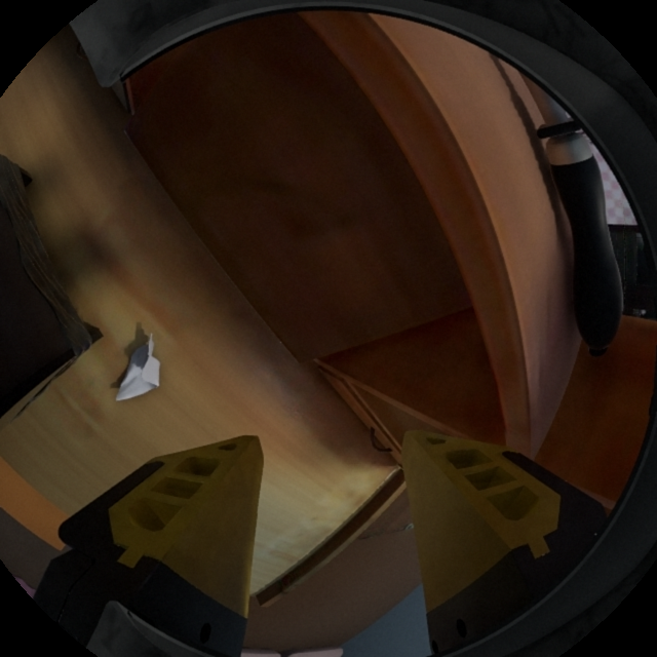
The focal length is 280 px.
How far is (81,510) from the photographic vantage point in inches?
1.24

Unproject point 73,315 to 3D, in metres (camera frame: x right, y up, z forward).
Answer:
(-0.217, 0.011, 0.164)

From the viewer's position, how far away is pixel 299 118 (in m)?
0.161

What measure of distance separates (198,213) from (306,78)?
0.509ft

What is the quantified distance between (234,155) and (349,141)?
3.75 inches

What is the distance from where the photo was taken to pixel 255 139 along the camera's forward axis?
6.95 inches

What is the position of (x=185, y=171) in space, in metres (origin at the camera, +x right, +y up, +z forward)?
(-0.132, 0.144, 0.203)

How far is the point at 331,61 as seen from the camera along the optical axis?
12.8cm

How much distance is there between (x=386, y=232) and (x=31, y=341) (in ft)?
0.873

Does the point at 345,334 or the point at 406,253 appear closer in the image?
the point at 406,253

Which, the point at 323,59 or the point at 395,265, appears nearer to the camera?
the point at 323,59

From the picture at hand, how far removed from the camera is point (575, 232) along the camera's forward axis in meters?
0.075

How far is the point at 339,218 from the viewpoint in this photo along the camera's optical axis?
0.205 metres

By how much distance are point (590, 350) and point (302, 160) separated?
227 mm

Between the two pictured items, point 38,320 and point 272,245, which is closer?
point 38,320

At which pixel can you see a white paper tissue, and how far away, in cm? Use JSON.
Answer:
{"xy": [147, 378], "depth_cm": 20.9}

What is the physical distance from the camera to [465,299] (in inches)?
8.64

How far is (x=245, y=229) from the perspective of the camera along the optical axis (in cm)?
22.9
